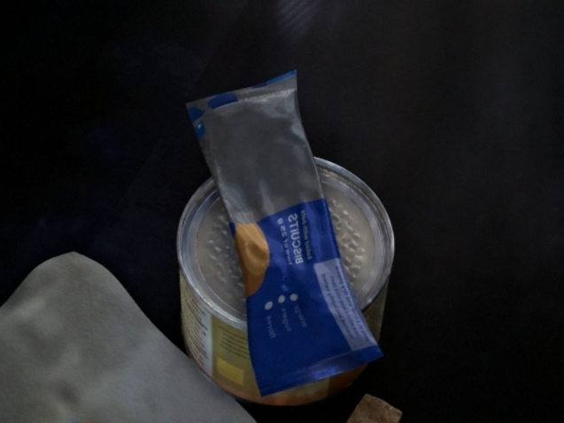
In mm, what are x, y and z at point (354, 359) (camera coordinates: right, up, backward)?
(27, -54, -569)

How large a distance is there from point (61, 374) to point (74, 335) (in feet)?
0.061

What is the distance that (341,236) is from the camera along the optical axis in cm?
61.3

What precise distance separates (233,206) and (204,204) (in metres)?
0.023

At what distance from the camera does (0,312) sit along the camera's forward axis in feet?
2.135

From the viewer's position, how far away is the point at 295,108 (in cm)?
62.9

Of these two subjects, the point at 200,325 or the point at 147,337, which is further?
the point at 147,337

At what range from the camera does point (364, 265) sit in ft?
1.986

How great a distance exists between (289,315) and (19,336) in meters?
0.133

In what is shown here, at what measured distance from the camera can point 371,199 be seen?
0.620m

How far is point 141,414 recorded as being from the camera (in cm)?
62.6

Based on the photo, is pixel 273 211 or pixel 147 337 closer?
pixel 273 211

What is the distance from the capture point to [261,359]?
1.852 feet

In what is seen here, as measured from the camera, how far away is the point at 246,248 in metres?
0.586

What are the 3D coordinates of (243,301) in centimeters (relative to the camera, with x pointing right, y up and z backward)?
(-1.5, -3.5, -59.4)

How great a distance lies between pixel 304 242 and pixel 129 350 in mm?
98
